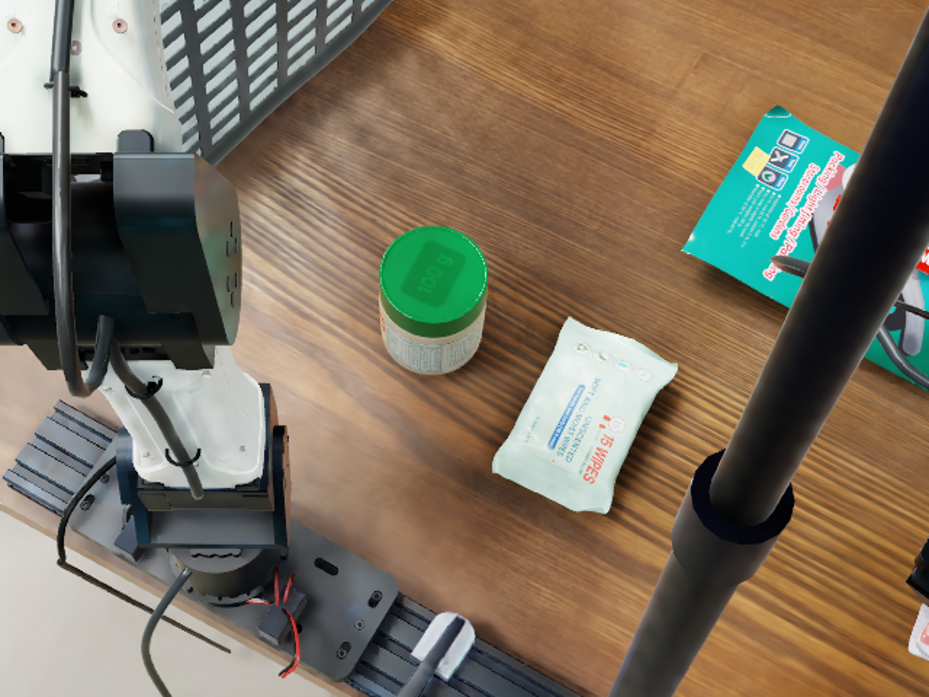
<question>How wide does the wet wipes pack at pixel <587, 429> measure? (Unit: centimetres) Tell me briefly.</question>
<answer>7.0 cm or so.</answer>
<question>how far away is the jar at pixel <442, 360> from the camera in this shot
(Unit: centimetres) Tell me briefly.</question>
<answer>97.8 cm or so.</answer>
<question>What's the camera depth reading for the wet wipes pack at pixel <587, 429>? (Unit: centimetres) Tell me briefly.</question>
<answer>Looks like 96.5 cm.</answer>
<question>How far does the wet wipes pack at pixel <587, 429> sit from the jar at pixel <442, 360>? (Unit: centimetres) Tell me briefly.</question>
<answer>Somewhere around 10.1 cm.</answer>
